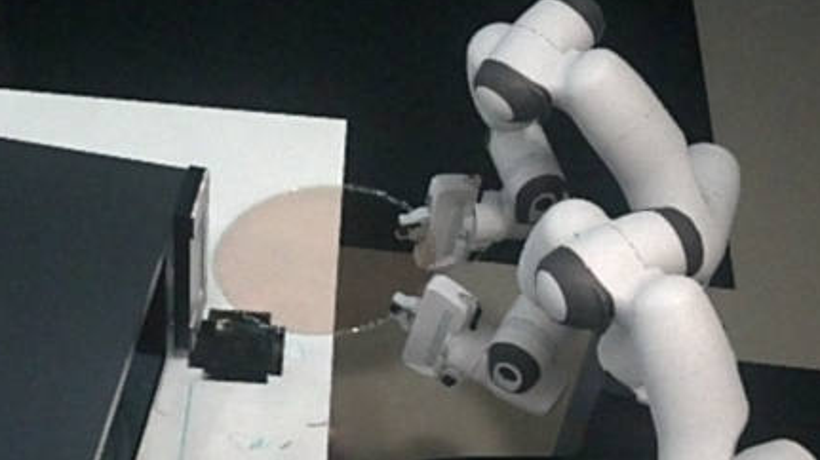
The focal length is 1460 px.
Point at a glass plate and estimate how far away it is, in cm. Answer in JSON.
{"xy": [309, 270], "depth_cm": 236.4}
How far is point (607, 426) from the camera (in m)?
2.382
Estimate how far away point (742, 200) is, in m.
3.726
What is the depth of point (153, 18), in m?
4.014
